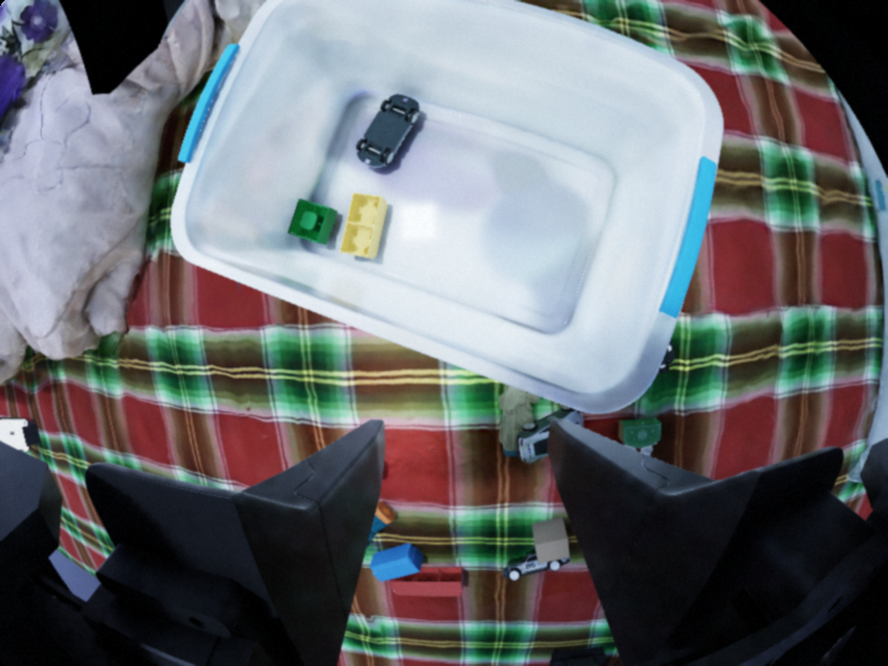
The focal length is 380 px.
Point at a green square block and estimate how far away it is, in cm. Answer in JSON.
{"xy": [310, 217], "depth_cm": 25.8}
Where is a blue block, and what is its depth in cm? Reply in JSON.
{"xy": [400, 562], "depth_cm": 29.1}
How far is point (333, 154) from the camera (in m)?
0.27
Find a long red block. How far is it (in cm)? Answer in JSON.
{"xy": [450, 575], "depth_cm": 31.4}
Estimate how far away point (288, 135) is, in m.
0.22
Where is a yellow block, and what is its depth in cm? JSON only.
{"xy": [369, 235], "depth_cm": 26.6}
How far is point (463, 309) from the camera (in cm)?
25.3
